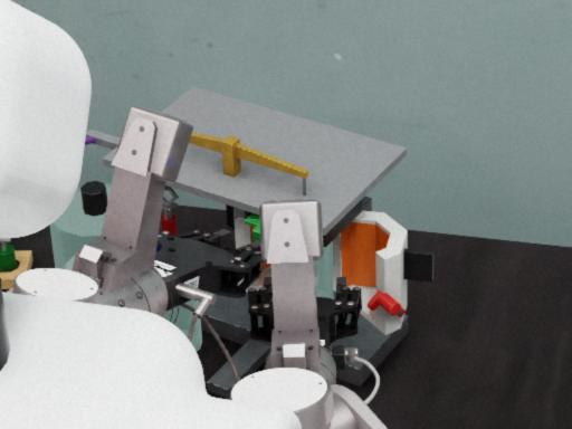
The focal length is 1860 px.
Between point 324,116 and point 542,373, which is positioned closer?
point 542,373

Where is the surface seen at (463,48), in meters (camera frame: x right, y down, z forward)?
(0.199, -0.187, 2.091)

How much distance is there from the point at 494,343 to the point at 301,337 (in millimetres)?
422

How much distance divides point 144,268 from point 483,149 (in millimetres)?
851

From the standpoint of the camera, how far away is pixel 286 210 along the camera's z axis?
4.618 feet

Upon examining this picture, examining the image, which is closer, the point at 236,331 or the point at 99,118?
the point at 236,331

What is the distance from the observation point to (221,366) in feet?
5.821

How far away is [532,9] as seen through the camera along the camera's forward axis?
2043 millimetres

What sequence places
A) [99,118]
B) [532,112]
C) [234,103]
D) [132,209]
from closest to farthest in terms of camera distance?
[132,209] < [234,103] < [532,112] < [99,118]

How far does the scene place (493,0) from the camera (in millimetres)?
2049

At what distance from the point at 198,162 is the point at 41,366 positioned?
67.0 centimetres

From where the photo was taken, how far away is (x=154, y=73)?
86.94 inches

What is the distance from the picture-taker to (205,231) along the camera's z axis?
6.446ft

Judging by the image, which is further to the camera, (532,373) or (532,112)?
(532,112)

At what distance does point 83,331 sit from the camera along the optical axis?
1.029 meters

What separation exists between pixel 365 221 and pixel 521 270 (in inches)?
11.43

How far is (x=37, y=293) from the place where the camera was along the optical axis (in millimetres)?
1278

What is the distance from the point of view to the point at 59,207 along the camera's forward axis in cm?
97.3

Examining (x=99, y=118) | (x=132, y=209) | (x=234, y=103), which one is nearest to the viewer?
(x=132, y=209)

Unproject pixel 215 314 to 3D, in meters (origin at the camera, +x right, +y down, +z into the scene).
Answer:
(-0.069, 0.097, 1.806)

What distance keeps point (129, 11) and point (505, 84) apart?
446 millimetres

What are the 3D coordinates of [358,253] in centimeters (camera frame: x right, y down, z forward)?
(6.5, 3.5, 167.7)

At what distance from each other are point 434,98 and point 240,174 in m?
0.547
